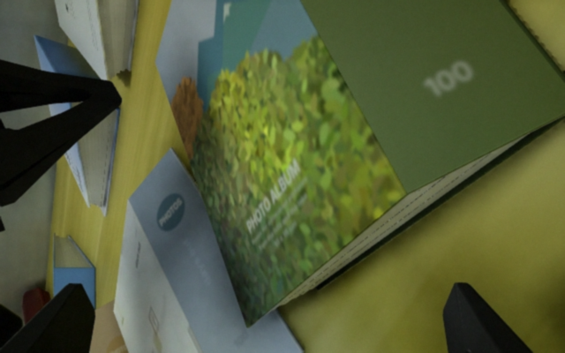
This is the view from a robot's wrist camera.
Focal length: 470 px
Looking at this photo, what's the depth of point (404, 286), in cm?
Somewhere near 17.8 centimeters.
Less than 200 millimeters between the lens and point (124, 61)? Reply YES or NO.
NO
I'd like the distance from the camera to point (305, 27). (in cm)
16.5 centimeters or so.
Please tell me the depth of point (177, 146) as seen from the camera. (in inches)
13.1 inches or so.
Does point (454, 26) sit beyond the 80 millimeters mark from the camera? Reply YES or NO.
YES
